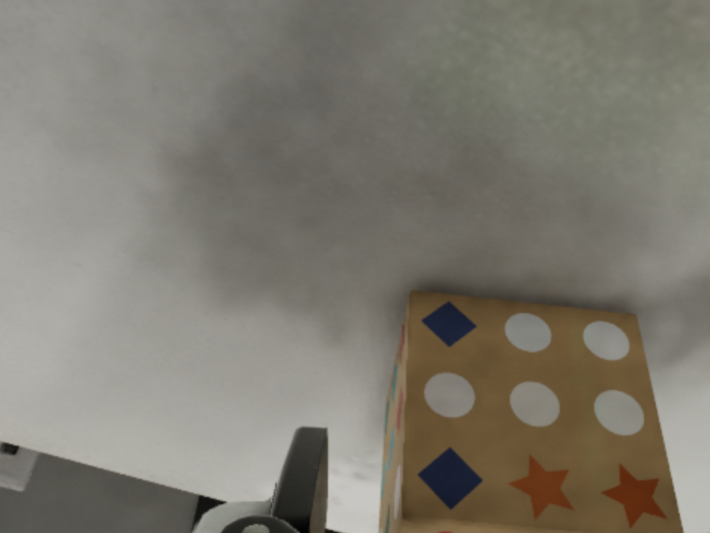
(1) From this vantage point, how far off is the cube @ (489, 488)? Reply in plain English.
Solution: Looks like 14.1 centimetres.
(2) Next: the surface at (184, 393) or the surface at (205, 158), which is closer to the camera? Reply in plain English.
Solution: The surface at (205, 158) is closer to the camera.
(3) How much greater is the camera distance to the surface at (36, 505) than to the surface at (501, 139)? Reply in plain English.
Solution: Around 87.5 centimetres deeper.
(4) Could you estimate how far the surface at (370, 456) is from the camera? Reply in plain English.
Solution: 24.7 centimetres or so.
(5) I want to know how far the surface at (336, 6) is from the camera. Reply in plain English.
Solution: The camera is 12.0 centimetres from the surface at (336, 6).
